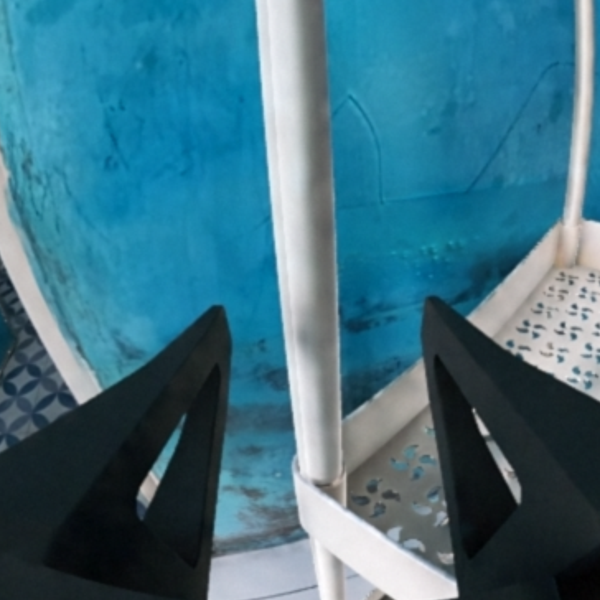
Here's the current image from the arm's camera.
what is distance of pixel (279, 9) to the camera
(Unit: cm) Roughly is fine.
8
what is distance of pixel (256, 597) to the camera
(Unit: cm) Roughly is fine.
62
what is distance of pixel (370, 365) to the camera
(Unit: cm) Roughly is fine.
47
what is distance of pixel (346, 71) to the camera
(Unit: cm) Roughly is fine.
28
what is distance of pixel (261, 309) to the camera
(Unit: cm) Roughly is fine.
39
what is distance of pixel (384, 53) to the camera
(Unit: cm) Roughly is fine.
28
